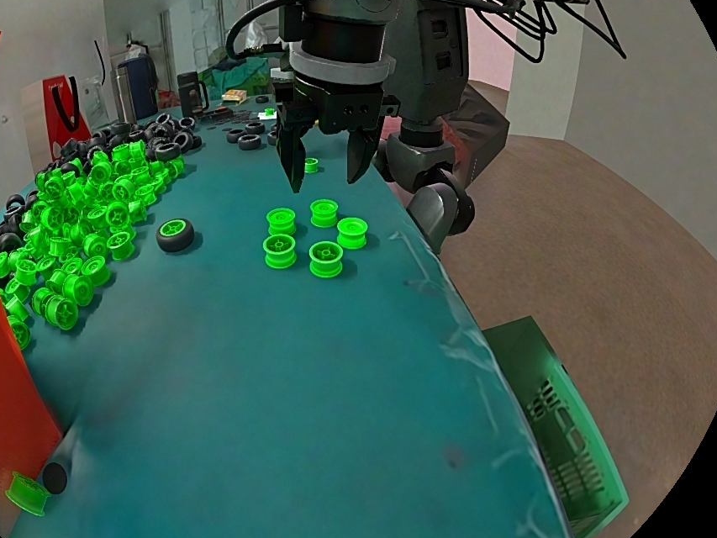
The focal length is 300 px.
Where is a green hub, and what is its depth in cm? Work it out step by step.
Position in the image: (329, 268)
Endpoints: (326, 241), (326, 277)
Size in pixels = 277 − 241 = 36 px
True size ≈ 3.8 cm
Distance from the camera = focal length × true size / size in pixels = 300 × 3.8 / 36 = 31.7 cm
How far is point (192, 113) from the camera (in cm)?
85.6
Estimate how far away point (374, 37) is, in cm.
14.0
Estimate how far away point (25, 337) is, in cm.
20.9
